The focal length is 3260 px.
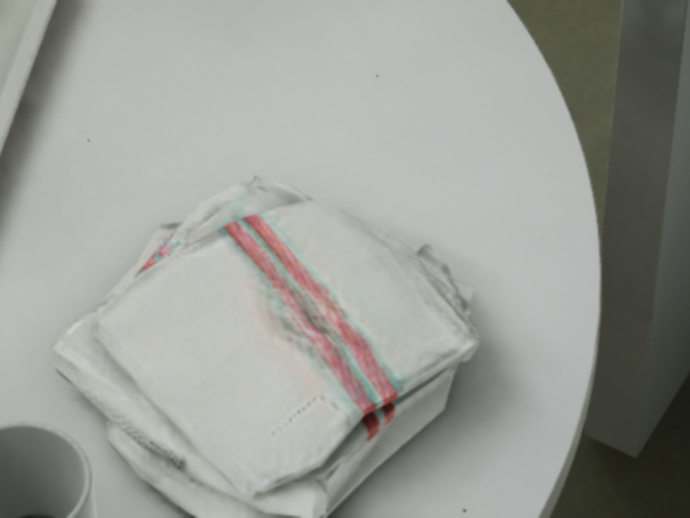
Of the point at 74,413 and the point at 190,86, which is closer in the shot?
the point at 74,413

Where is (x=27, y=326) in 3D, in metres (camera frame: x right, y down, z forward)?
(-0.196, 0.042, 2.019)

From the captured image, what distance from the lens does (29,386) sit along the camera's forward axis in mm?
1991

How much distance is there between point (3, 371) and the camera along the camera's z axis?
1.999 metres

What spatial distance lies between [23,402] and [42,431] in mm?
129

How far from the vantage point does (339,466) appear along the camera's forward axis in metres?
1.909

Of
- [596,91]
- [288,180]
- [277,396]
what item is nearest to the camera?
[277,396]

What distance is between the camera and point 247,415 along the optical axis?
74.62 inches

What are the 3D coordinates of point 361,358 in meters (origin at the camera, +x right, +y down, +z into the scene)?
(0.010, 0.058, 1.911)

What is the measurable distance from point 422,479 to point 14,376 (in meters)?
0.260

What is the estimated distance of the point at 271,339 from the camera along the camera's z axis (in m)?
1.912

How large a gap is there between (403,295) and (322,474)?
125 mm

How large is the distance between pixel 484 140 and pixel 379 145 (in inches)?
2.67

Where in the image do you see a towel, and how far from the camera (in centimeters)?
[311,301], 192.6 centimeters

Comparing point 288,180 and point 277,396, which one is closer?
point 277,396

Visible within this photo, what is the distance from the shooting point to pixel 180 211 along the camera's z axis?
2.073 m

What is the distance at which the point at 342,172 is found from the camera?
209.1cm

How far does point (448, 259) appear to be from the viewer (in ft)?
6.714
